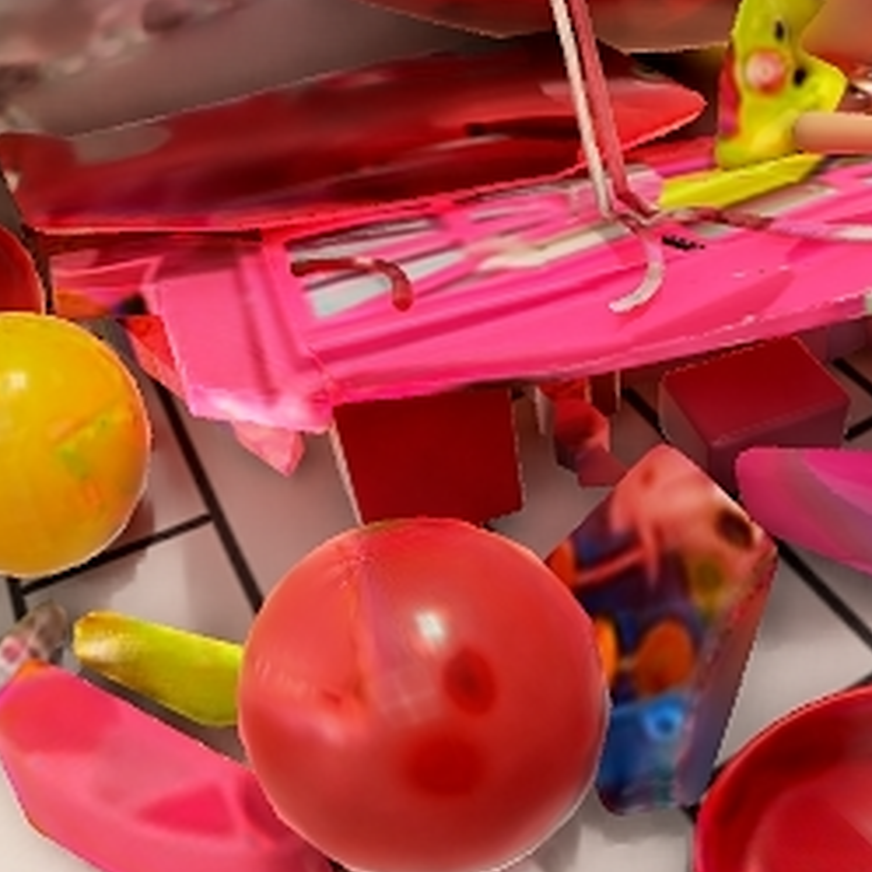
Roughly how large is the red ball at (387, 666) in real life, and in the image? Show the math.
Actual span ≈ 6.2 cm
Endpoints: (292, 571), (553, 831)
Span in pixels = sqrt((553 - 292)^2 + (831 - 571)^2) = 368 px
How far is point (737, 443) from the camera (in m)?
0.272
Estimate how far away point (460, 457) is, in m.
0.263
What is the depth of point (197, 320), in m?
0.255
